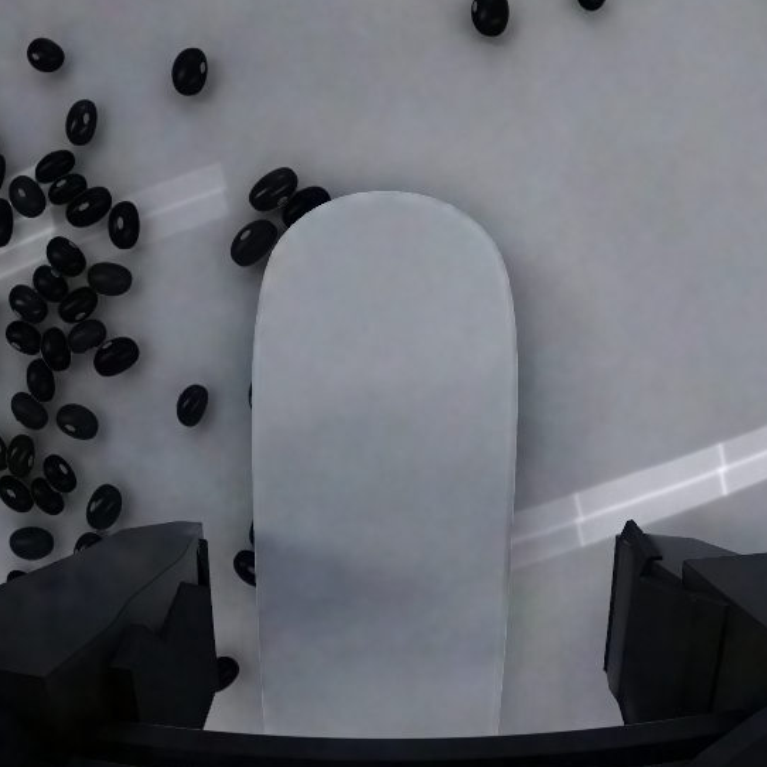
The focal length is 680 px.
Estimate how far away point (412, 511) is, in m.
0.089
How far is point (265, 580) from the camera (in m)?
0.090
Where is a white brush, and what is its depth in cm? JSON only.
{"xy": [338, 640], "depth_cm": 9.1}
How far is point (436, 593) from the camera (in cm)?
9.0
